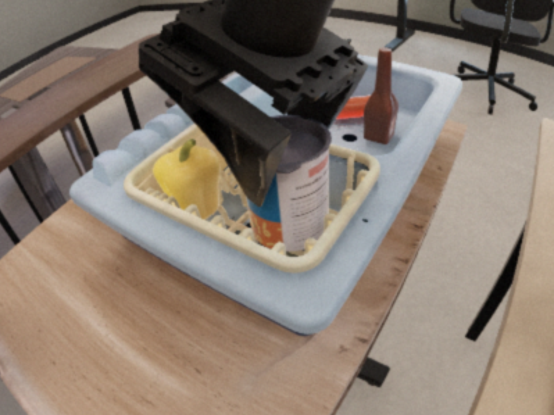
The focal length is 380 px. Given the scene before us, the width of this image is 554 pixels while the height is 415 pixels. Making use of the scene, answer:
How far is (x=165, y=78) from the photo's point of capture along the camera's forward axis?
7.79 inches

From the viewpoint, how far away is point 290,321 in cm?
20.8

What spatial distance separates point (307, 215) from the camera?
0.268m

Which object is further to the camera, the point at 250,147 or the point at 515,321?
the point at 515,321

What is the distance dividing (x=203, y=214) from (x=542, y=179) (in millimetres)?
454

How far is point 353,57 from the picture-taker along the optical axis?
0.738 feet

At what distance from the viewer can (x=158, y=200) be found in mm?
279

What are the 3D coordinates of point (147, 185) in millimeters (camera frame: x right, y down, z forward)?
(-107, -19, 305)

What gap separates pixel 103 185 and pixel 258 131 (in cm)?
19.2

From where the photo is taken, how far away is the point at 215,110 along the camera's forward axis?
19.2 centimetres

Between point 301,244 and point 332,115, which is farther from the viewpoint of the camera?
point 301,244

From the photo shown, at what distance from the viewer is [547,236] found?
371 millimetres

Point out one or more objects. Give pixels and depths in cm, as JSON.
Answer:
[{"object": "light blue toy sink", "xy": [261, 294], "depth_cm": 21.9}, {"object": "yellow bell pepper", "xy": [190, 179], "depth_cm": 27.4}, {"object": "brown bottle", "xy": [381, 115], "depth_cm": 39.9}]

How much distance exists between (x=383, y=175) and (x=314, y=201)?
0.069 meters

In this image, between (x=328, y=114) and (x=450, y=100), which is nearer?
(x=328, y=114)

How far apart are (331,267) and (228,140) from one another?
99 mm

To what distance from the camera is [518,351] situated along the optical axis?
278 mm

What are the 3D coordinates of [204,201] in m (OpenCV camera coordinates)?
(-0.057, -0.005, 0.300)
